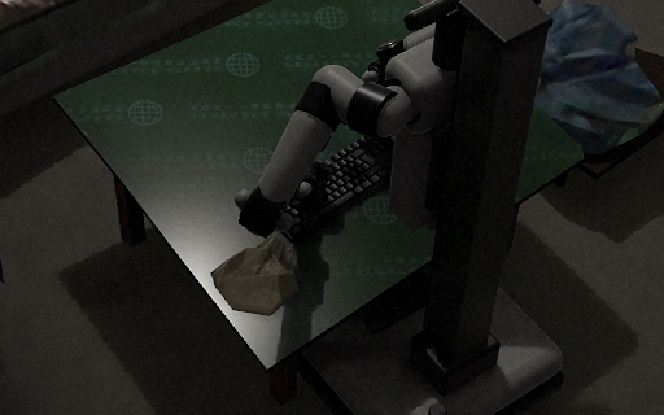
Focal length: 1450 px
Prompt: Checking: how far is the beige cloth at column 269, row 278 from my camera right now?
Response: About 3.03 m.

Prompt: What depth does the camera see the spot at pixel column 296, row 350 at?
Response: About 2.95 m.

Prompt: What depth does the camera see the spot at pixel column 571, row 104 at?
Response: About 3.61 m.

Prompt: Measure the straight-line distance from the beige cloth at column 269, row 278 to the spot at pixel column 569, row 113.
Response: About 0.99 m.

